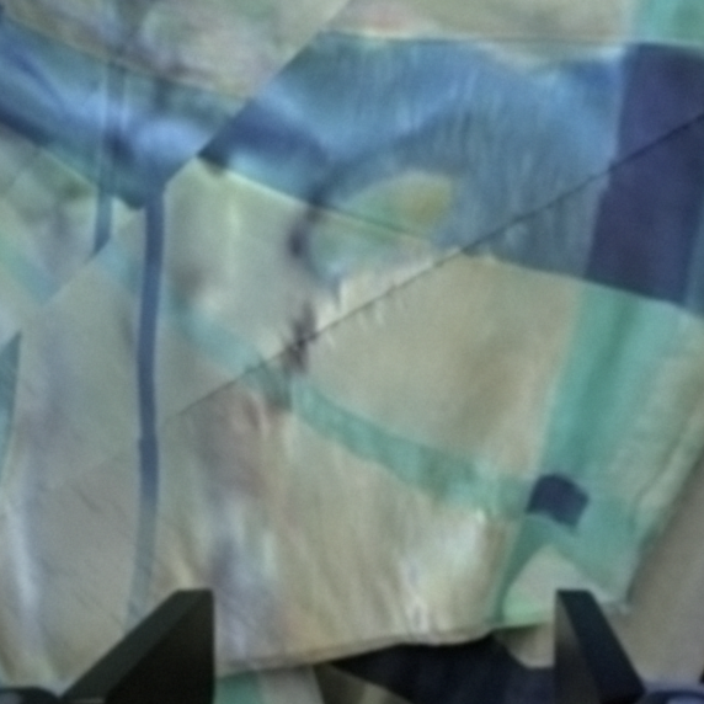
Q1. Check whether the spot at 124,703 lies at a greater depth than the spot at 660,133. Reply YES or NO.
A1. NO

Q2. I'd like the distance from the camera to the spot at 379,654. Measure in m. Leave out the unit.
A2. 0.240

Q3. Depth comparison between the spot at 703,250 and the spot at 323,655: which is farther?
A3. spot at 323,655

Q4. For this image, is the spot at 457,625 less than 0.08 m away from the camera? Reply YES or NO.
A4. NO

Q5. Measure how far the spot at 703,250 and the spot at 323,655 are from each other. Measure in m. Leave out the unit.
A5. 0.170

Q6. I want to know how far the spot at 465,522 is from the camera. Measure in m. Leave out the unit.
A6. 0.193

